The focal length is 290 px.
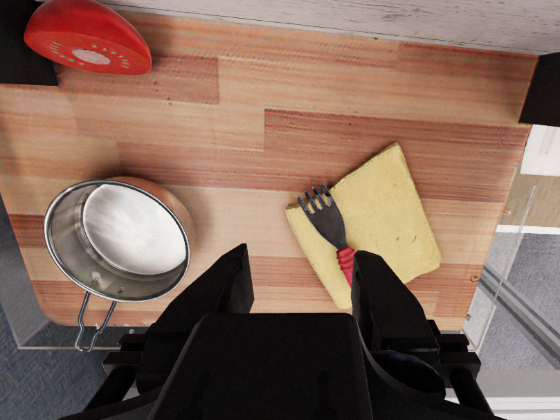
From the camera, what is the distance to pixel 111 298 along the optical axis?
0.25 m

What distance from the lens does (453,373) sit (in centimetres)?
7.0

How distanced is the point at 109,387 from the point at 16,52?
20.4 centimetres

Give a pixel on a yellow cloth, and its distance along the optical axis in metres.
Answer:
(374, 187), 0.221 metres

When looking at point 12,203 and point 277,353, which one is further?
point 12,203

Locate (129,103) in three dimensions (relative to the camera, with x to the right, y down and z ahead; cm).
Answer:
(-10.1, -7.3, 22.3)

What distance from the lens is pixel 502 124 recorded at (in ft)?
0.67

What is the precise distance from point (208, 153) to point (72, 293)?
0.18 metres

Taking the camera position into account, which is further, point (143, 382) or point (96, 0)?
point (96, 0)

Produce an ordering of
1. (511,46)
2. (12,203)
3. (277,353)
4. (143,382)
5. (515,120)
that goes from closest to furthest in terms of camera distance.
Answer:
(277,353) < (143,382) < (511,46) < (515,120) < (12,203)

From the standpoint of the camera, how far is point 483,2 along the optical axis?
4.32 inches

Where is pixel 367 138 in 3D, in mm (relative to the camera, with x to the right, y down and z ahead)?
(68, -54, 216)

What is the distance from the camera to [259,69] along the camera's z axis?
0.21 m

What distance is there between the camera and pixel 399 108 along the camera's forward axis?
0.21 m

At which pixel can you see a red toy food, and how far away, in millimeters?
(61, 29), 167 millimeters

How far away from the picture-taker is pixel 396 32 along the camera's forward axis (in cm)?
17.3

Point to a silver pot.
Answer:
(100, 252)

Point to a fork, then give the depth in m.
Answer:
(331,233), 0.236 m

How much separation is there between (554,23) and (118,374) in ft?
0.71

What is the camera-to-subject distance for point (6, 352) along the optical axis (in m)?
0.34

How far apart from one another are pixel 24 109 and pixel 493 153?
13.47 inches
